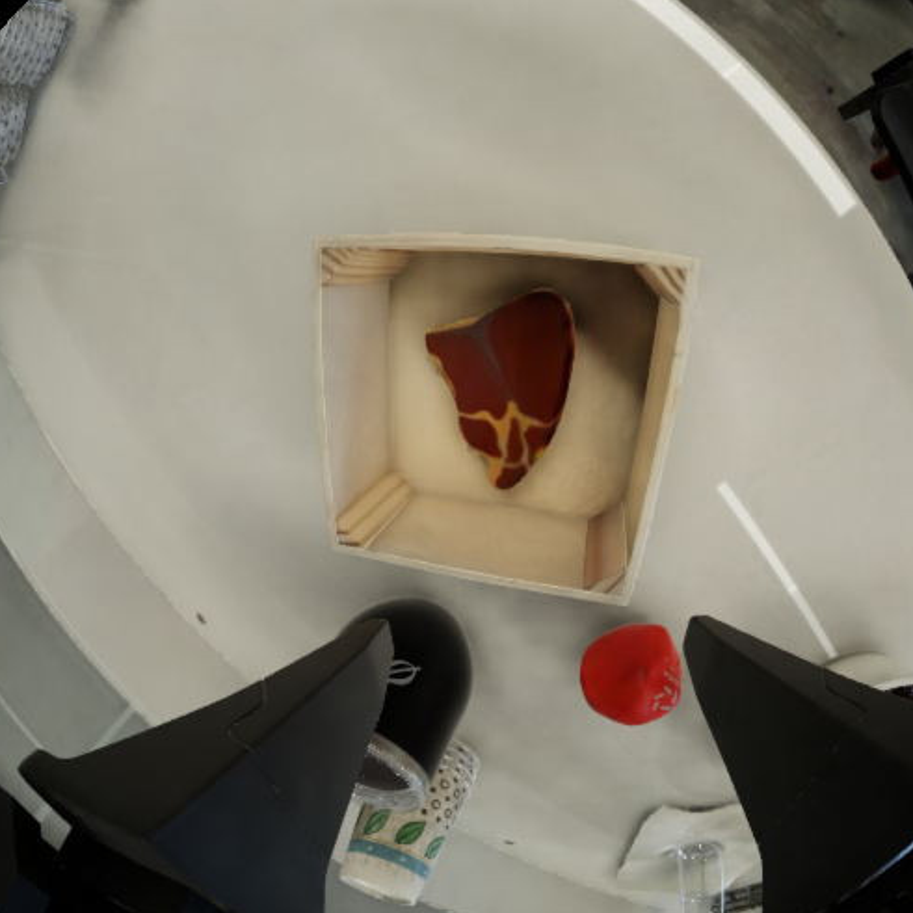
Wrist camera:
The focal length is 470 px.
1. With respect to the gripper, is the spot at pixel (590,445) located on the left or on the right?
Right.
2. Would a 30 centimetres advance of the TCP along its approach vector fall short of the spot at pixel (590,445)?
No.
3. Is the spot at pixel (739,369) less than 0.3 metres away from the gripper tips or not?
Yes.
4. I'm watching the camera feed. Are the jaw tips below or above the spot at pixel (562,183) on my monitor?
Below.
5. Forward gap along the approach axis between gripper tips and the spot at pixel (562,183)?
About 13.1 centimetres.
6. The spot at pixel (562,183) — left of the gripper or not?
No.
